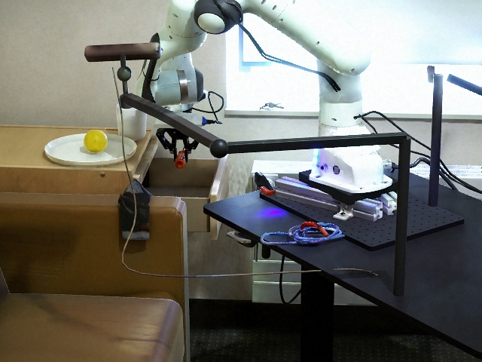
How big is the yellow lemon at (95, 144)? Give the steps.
Actual size ~ 6.7 cm
Edge pixels: (95, 129), (95, 153)
Apparent size = 153 - 129 = 24 px
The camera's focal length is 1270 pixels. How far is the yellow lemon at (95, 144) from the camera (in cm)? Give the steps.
Distance = focal length * actual size / apparent size = 1270 * 6.7 / 24 = 354.5 cm
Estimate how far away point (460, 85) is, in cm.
307.1
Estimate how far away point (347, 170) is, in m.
3.15
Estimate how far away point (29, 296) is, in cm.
341.0
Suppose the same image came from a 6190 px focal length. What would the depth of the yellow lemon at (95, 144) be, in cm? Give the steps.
Distance = focal length * actual size / apparent size = 6190 * 6.7 / 24 = 1728.0 cm
